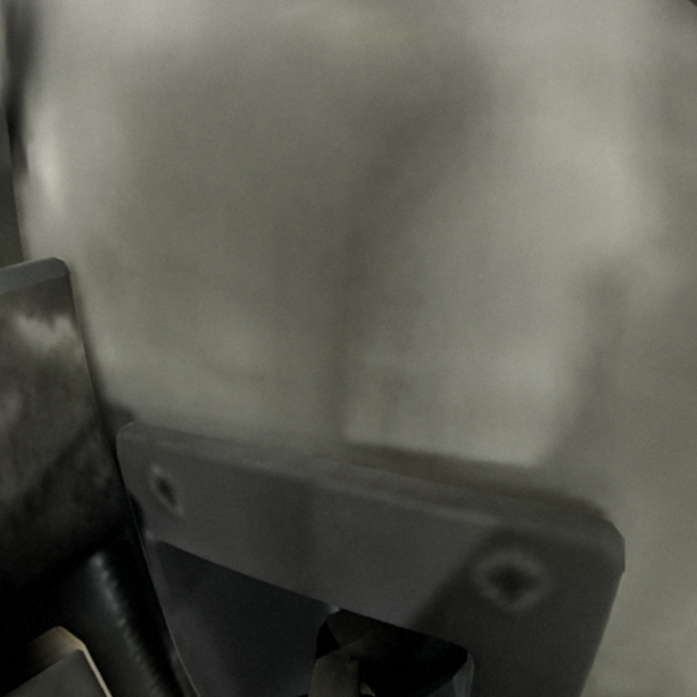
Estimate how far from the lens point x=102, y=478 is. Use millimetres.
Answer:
Relative to the camera, point x=102, y=478 sits at a depth of 69 mm.
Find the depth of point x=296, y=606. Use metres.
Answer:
From where the picture was taken, point x=296, y=606 is about 0.103 m away.
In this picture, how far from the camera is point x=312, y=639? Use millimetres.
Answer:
In this image, the depth of point x=312, y=639 is roughly 109 mm.
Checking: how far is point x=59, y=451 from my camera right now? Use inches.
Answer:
The depth of point x=59, y=451 is 2.5 in.
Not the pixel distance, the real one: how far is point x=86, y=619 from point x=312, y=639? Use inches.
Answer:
The actual distance between point x=86, y=619 and point x=312, y=639 is close to 2.5 in.
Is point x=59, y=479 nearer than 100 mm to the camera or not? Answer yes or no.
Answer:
Yes.
